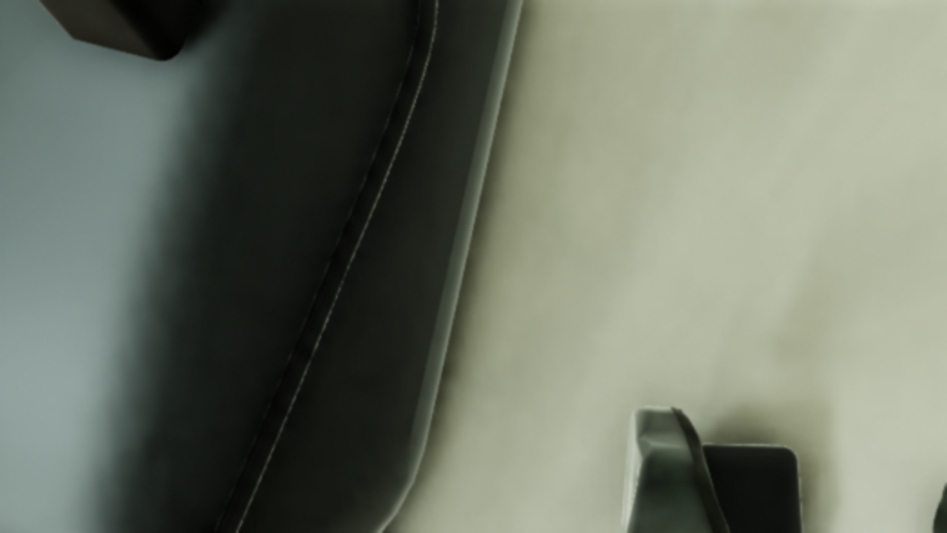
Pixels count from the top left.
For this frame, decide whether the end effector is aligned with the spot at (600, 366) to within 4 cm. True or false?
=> True.
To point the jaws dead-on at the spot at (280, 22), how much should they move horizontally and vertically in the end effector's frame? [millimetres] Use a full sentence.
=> To line the gripper up with the spot at (280, 22) in its own frame, it should move 85 mm to the left and 50 mm up.
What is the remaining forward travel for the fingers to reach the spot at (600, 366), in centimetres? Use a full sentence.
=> Looking down the gripper's axis, the fingertips are behind the spot at (600, 366) by 3.6 cm.
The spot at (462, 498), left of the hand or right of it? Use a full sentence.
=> The spot at (462, 498) is positioned to the gripper's left.
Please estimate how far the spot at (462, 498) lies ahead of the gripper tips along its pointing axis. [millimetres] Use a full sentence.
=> The fingertips would draw even with the spot at (462, 498) after a forward move of 24 mm.
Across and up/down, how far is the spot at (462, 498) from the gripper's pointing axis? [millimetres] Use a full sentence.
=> To line the gripper up with the spot at (462, 498) in its own frame, it should move 48 mm to the left and 26 mm down.
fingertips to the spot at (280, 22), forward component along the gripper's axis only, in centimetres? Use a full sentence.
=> To be level with the spot at (280, 22), the gripper must still advance 7.0 cm.
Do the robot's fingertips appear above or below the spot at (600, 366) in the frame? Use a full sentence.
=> In the frame, the robot's fingertips are below the spot at (600, 366).
